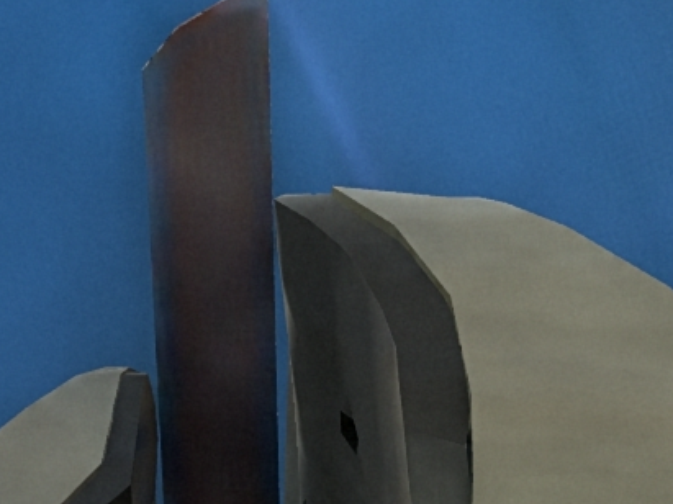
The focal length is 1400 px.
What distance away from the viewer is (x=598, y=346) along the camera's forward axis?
0.201ft

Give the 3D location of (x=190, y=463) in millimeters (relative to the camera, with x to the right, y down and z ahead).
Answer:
(-11, 16, 103)

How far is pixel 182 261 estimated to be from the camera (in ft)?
0.31

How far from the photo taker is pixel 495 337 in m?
0.06

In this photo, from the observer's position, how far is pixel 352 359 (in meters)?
0.07

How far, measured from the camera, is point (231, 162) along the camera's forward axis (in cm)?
9.3

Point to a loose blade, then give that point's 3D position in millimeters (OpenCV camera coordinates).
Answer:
(203, 485), at (-10, 17, 104)

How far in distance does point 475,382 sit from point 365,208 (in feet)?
0.05

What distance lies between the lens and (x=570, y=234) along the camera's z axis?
0.229 ft

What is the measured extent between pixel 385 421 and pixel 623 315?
0.040 ft

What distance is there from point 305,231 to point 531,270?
0.039 ft

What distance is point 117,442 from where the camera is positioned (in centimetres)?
8.5

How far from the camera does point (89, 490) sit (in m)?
0.08

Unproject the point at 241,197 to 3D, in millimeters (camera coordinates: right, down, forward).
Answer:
(-6, -4, 94)
